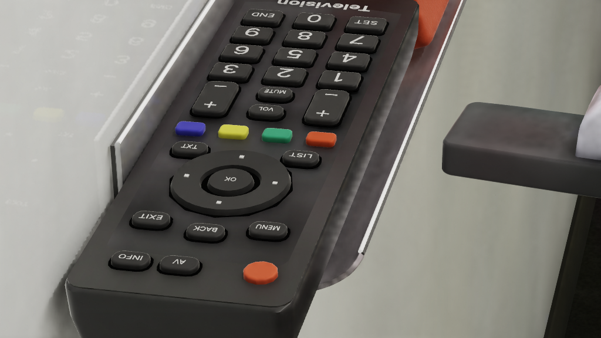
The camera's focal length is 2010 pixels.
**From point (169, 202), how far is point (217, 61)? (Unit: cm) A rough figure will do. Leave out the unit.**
7

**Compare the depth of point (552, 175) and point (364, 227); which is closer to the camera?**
point (552, 175)

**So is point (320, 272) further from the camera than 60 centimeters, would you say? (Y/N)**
N

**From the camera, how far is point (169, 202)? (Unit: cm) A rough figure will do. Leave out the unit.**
46

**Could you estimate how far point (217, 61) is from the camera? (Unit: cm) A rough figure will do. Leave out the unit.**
52

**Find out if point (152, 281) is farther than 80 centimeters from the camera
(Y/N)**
N

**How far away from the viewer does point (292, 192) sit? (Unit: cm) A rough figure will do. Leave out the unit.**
46

